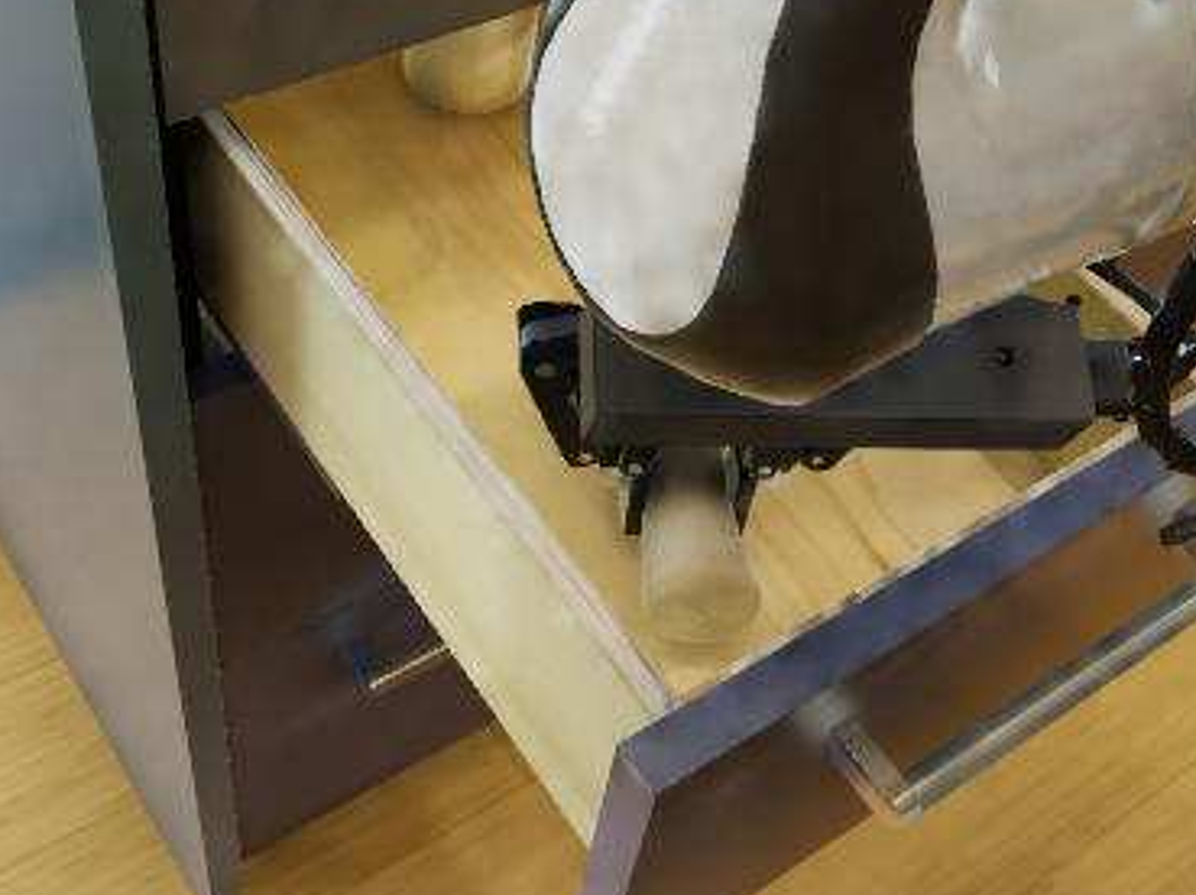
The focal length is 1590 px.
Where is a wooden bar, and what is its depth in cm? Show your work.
Position in the image: (717, 578)
Edge pixels: (642, 544), (741, 544)
Apparent span = 741 - 642 = 99 px
True span ≈ 3.5 cm
Depth = focal length × true span / apparent span = 1590 × 3.5 / 99 = 56.2 cm
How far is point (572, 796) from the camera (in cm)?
54.0
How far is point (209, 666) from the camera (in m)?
0.82
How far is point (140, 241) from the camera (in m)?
0.59
